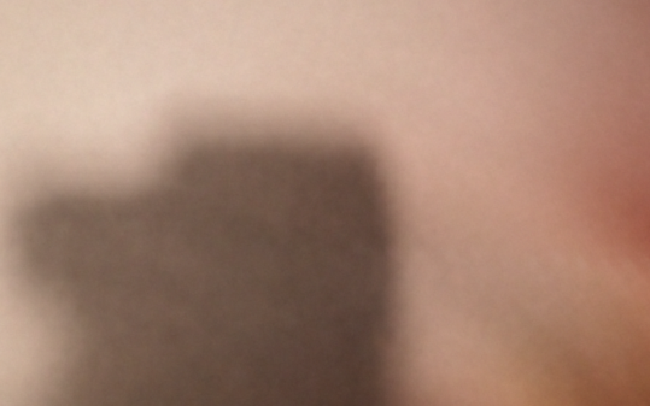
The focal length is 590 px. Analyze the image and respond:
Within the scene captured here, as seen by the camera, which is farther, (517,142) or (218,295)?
(517,142)

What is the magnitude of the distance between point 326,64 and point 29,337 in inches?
3.39

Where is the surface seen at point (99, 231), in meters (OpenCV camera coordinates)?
(-0.042, 0.005, 0.106)

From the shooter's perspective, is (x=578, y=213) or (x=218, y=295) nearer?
(x=218, y=295)

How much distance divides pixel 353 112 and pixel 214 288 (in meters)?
0.05

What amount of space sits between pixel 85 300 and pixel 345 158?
60 mm

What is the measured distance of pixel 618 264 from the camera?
0.14 m

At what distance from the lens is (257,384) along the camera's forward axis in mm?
101

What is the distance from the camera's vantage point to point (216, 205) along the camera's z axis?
0.12m

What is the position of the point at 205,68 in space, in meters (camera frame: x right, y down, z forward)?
(-0.027, -0.030, 0.129)

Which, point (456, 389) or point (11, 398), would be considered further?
point (456, 389)

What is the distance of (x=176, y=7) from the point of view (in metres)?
0.14

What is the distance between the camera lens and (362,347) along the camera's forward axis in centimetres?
11.0

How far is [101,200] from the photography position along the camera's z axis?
0.11m

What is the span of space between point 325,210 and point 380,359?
0.03 meters

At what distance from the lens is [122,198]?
0.11 metres

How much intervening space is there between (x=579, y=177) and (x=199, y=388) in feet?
0.33

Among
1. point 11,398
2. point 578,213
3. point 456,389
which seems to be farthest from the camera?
point 578,213

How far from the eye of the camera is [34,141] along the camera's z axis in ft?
0.36

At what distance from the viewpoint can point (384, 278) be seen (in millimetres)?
117

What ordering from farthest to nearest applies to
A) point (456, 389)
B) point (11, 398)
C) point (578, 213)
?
point (578, 213)
point (456, 389)
point (11, 398)

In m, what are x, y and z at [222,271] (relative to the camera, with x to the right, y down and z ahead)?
(-0.019, 0.013, 0.109)
